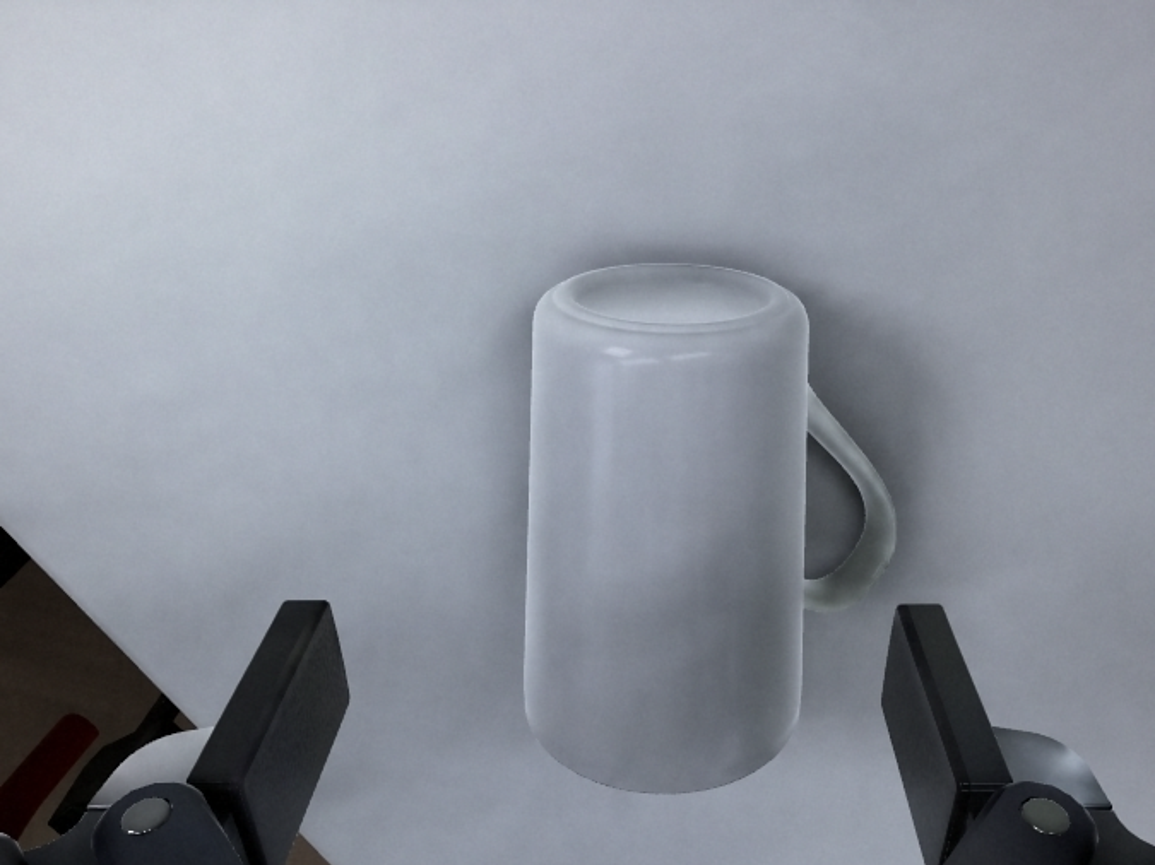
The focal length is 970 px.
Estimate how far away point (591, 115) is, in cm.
25.6
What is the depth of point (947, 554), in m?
0.325
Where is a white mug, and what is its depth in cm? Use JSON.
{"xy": [687, 674], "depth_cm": 25.0}
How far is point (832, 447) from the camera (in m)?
0.282
